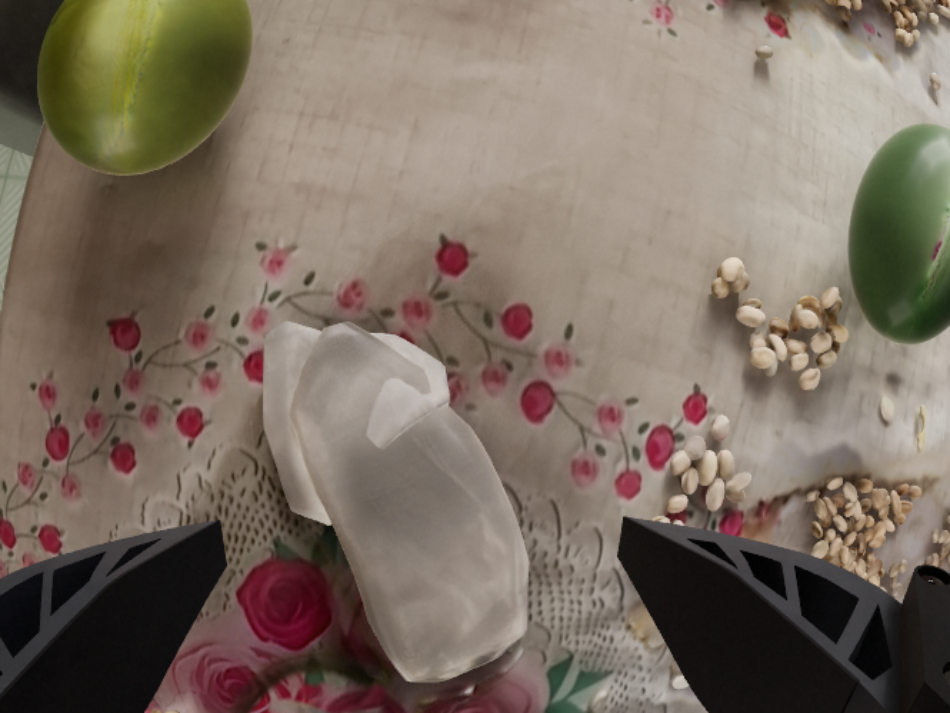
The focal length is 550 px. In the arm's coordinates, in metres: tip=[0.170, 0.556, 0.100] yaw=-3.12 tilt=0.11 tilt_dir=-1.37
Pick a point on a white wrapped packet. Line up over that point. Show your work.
White wrapped packet: pixel (457, 589)
Where the gripper would land: (422, 521)
Error right in the image ≈ 0.011 m
Error up in the image ≈ -0.021 m
Image right, in the arm's axes = (cos(yaw), sin(yaw)) = (cos(-3.12), sin(-3.12)) = (-1.000, -0.022)
Image up, in the arm's axes = (-sin(yaw), cos(yaw)) = (0.022, -1.000)
Move = error right · image right + error up · image up = 0.011 · (-1.000, -0.022) + (-0.021) · (0.022, -1.000) = (-0.011, 0.021) m
Goal = tip + move = (0.170, 0.556) + (-0.011, 0.021) = (0.159, 0.577) m
Length of the move = √((-0.011)² + 0.021²) = 0.024 m
Lined up to begin with (within 0.02 m)? 0.024 ≥ 0.02, so no
